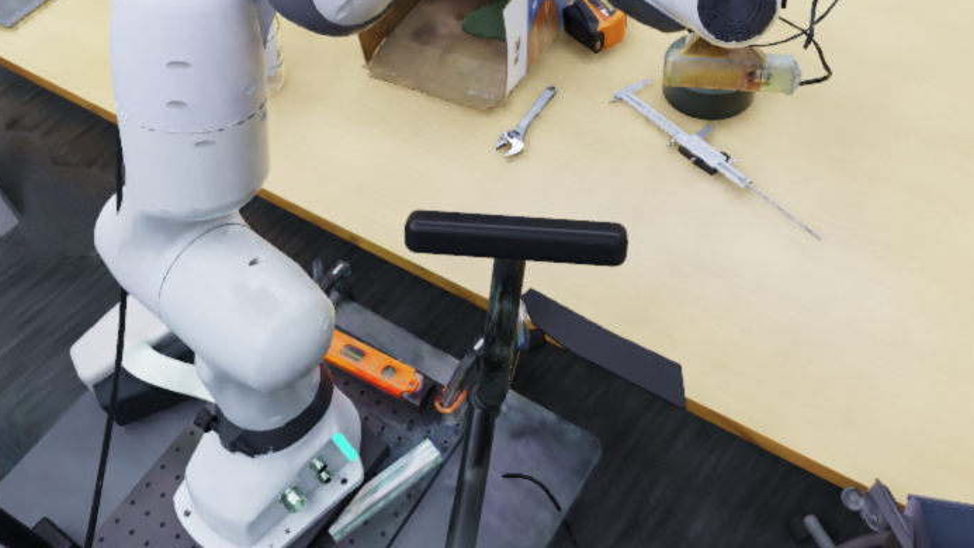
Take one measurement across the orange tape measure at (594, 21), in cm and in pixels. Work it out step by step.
Physical size ~ 8.8 cm
Edges: (573, 3), (618, 43)
Apparent size = sqrt((618 - 573)**2 + (43 - 3)**2) = 60 px
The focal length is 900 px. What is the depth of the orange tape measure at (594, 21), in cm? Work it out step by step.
Depth = focal length * physical size / apparent size = 900 * 8.8 / 60 = 132.0 cm
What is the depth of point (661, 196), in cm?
114.6
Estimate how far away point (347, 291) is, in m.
1.258
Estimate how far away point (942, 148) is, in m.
1.147
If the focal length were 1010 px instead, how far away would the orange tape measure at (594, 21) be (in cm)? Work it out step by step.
Depth = focal length * physical size / apparent size = 1010 * 8.8 / 60 = 148.1 cm
